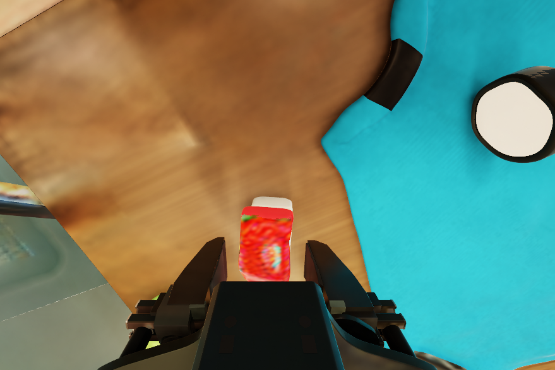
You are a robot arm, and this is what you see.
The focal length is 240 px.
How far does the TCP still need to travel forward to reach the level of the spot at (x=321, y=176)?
2.8 cm

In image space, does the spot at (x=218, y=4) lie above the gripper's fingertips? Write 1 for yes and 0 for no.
1

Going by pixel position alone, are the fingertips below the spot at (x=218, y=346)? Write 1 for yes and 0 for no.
0

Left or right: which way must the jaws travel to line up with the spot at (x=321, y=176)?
right

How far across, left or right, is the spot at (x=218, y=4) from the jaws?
left 2.4 cm

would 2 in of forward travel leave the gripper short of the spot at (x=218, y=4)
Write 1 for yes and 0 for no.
0

